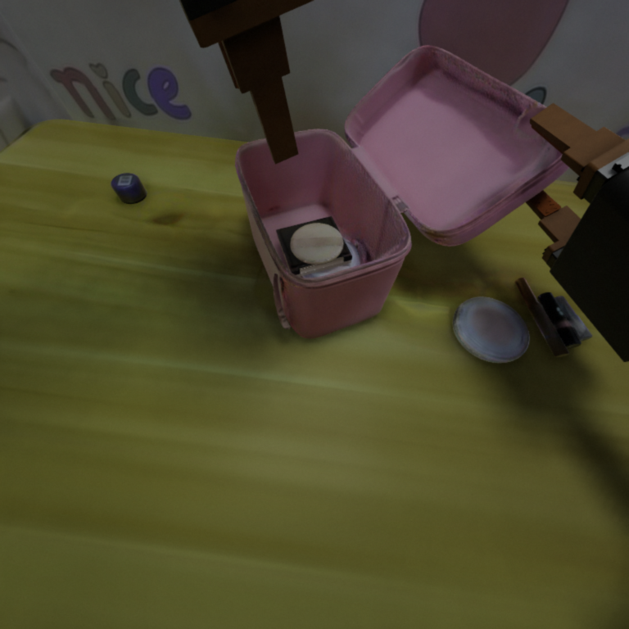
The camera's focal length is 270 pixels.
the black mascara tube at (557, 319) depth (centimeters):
29.1
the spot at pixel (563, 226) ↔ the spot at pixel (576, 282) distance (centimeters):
5.1
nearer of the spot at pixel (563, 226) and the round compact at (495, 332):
spot at pixel (563, 226)
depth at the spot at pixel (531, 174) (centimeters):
22.2
